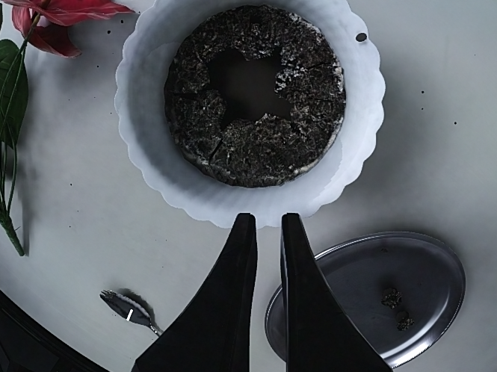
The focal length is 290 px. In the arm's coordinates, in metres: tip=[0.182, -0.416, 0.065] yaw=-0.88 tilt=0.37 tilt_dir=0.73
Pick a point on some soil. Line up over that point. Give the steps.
Soil: pixel (252, 50)
Where the gripper would land: (273, 185)
Offset right in the picture ≈ -0.011 m
Offset up in the picture ≈ 0.073 m
Picture right, in the arm's axes = (cos(yaw), sin(yaw)) = (cos(-0.88), sin(-0.88)) = (0.637, -0.771)
Picture up, in the arm's axes = (-sin(yaw), cos(yaw)) = (0.771, 0.637)
Move = offset right * picture right + offset up * picture up = -0.011 * (0.637, -0.771) + 0.073 * (0.771, 0.637) = (0.049, 0.055) m
New position = tip + move = (0.182, -0.416) + (0.049, 0.055) = (0.231, -0.361) m
Distance to move = sqrt(0.049^2 + 0.055^2) = 0.074 m
Lined up already (within 0.02 m)? 0.074 >= 0.02, so no
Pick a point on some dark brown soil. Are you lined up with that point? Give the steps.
Dark brown soil: pixel (335, 121)
Where the gripper would land: (273, 185)
Offset right in the picture ≈ 0.032 m
Offset up in the picture ≈ 0.036 m
Picture right, in the arm's axes = (cos(yaw), sin(yaw)) = (cos(-0.88), sin(-0.88)) = (0.637, -0.771)
Picture up, in the arm's axes = (-sin(yaw), cos(yaw)) = (0.771, 0.637)
Move = offset right * picture right + offset up * picture up = 0.032 * (0.637, -0.771) + 0.036 * (0.771, 0.637) = (0.048, -0.002) m
New position = tip + move = (0.182, -0.416) + (0.048, -0.002) = (0.230, -0.418) m
Distance to move = sqrt(0.048^2 + (-0.002)^2) = 0.048 m
Lined up (within 0.02 m)? 0.048 >= 0.02, so no
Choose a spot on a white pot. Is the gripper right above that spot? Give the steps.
White pot: pixel (137, 129)
Where the gripper would land: (273, 185)
Offset right in the picture ≈ -0.066 m
Offset up in the picture ≈ 0.036 m
Picture right, in the arm's axes = (cos(yaw), sin(yaw)) = (cos(-0.88), sin(-0.88)) = (0.637, -0.771)
Picture up, in the arm's axes = (-sin(yaw), cos(yaw)) = (0.771, 0.637)
Move = offset right * picture right + offset up * picture up = -0.066 * (0.637, -0.771) + 0.036 * (0.771, 0.637) = (-0.014, 0.074) m
New position = tip + move = (0.182, -0.416) + (-0.014, 0.074) = (0.168, -0.342) m
Distance to move = sqrt((-0.014)^2 + 0.074^2) = 0.075 m
Lined up (within 0.02 m)? 0.075 >= 0.02, so no
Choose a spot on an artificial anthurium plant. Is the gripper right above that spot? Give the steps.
Artificial anthurium plant: pixel (48, 31)
Where the gripper would land: (273, 185)
Offset right in the picture ≈ -0.203 m
Offset up in the picture ≈ 0.119 m
Picture right, in the arm's axes = (cos(yaw), sin(yaw)) = (cos(-0.88), sin(-0.88)) = (0.637, -0.771)
Picture up, in the arm's axes = (-sin(yaw), cos(yaw)) = (0.771, 0.637)
Move = offset right * picture right + offset up * picture up = -0.203 * (0.637, -0.771) + 0.119 * (0.771, 0.637) = (-0.038, 0.232) m
New position = tip + move = (0.182, -0.416) + (-0.038, 0.232) = (0.144, -0.184) m
Distance to move = sqrt((-0.038)^2 + 0.232^2) = 0.235 m
Lined up (within 0.02 m)? 0.235 >= 0.02, so no
